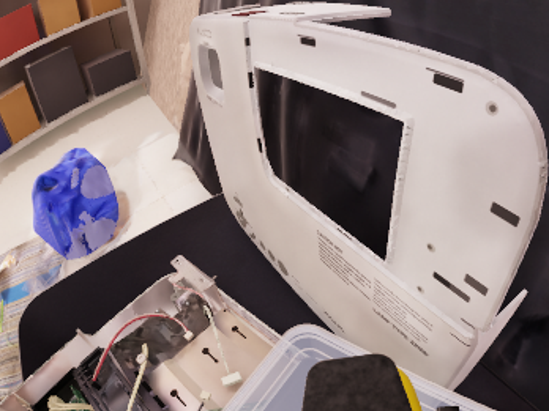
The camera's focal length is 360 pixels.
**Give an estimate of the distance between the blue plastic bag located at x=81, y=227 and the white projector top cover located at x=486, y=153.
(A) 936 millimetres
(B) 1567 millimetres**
A

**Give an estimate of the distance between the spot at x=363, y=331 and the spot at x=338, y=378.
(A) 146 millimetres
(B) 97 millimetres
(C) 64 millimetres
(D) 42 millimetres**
A

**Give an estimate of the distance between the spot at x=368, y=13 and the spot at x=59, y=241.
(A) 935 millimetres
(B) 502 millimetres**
A

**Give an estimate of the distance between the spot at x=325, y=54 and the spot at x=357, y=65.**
21 millimetres

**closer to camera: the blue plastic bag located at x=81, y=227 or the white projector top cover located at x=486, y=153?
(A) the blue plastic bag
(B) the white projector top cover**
B

